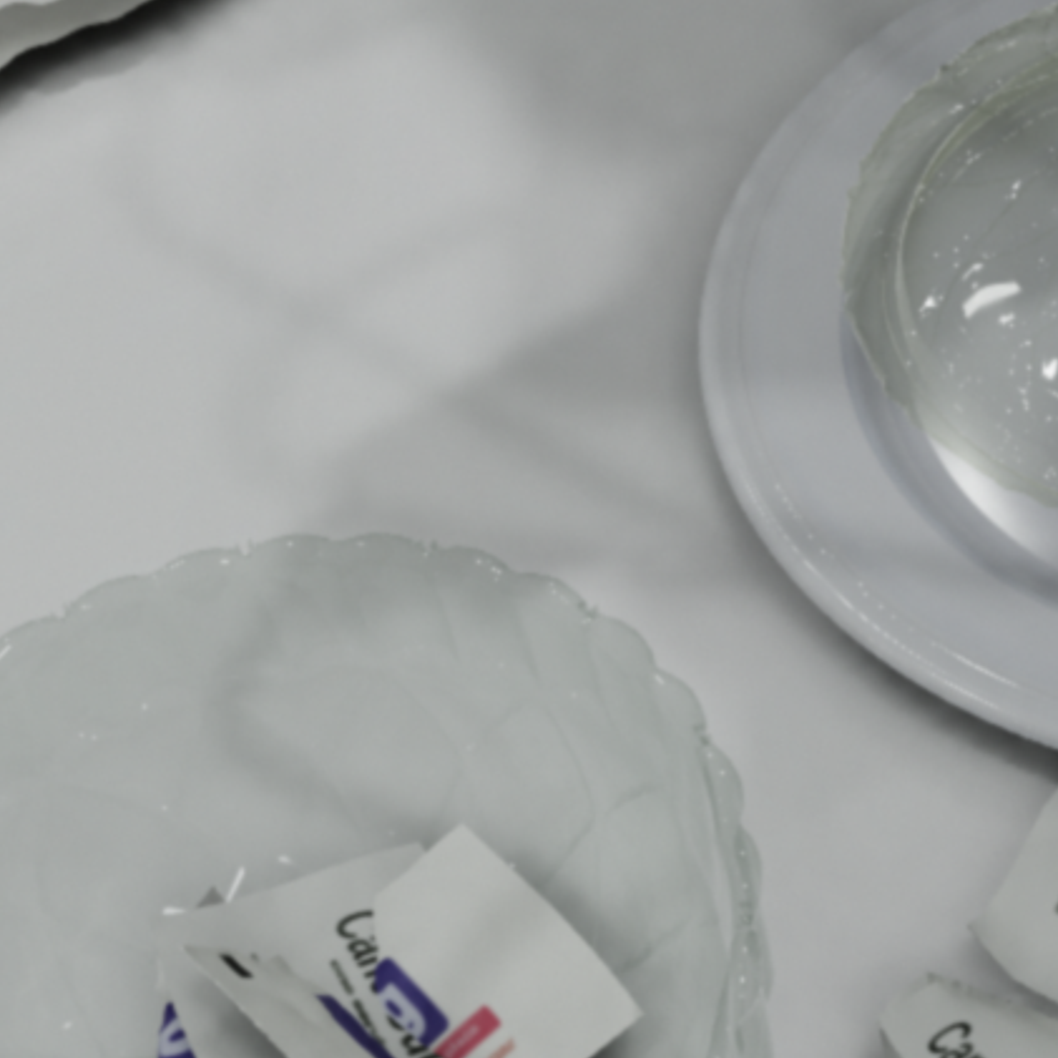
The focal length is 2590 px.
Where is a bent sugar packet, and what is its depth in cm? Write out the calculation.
Location: (443, 971)
Endpoints: (421, 1042), (554, 909)
Size in the image = √((554 - 421)² + (1042 - 909)²) = 188 px
Actual size ≈ 2.4 cm
Distance = focal length × actual size / size in the image = 2590 × 2.4 / 188 = 33.1 cm
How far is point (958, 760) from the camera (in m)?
0.37
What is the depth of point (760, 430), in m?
0.40
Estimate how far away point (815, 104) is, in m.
0.45
